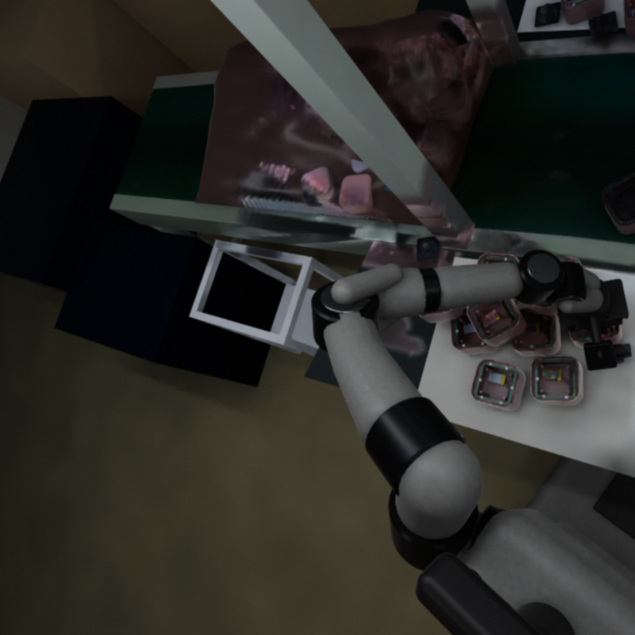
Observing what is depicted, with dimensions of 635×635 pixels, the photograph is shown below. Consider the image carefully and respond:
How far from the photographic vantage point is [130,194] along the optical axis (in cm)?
189.9

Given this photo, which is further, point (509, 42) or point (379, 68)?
point (379, 68)

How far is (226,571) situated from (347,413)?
30.95 inches

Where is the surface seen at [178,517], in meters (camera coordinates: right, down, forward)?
(-0.581, 0.839, 2.390)

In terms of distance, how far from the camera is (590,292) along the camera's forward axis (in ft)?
2.667

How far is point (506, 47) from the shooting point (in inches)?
47.09

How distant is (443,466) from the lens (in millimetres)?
511

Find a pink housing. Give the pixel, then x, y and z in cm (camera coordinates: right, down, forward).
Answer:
[507,382], at (37.0, 12.7, 107.7)

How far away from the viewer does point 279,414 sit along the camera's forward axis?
225.1 cm

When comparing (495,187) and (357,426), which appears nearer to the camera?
(357,426)

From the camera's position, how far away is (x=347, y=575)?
193.2 cm

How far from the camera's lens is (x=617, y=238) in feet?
3.433

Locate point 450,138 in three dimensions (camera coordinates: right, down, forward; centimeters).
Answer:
(29.5, -39.8, 123.0)

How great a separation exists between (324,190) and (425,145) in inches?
10.58

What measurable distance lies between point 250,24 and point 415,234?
0.724 metres

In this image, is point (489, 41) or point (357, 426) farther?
point (489, 41)

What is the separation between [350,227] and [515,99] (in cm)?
47.2

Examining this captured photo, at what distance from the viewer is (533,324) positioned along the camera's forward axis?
3.528 feet
